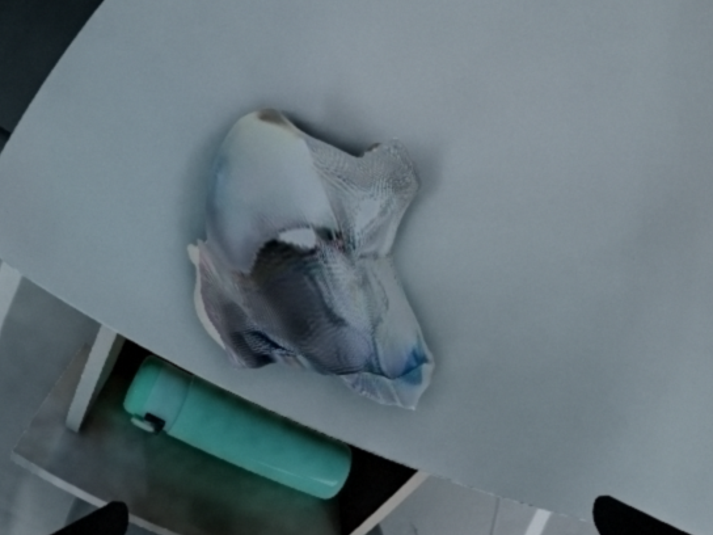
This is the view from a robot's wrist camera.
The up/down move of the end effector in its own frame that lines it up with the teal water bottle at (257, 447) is 17 cm down.
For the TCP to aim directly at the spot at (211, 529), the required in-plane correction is 12 cm left and 22 cm down.
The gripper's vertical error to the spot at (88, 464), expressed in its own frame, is 15 cm down.
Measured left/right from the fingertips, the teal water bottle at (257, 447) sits 9 cm left.
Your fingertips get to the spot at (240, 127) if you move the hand 4 cm left, 9 cm up and 8 cm forward.
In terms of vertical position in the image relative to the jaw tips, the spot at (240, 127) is further up.
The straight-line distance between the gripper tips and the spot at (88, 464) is 35 cm.
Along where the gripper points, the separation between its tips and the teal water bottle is 31 cm.
